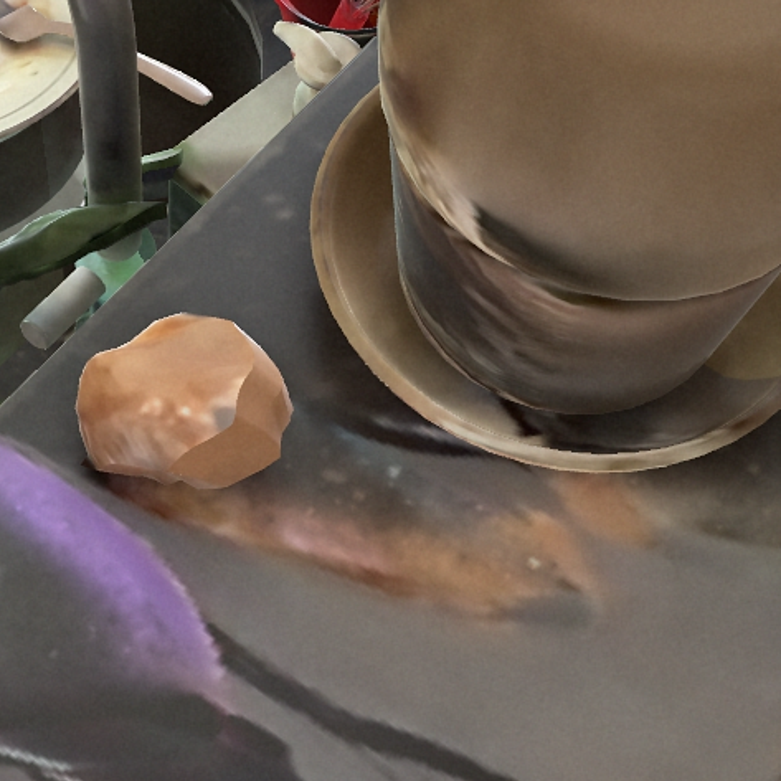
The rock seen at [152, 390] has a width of 7.8 centimeters.
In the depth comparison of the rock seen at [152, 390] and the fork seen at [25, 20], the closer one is the rock.
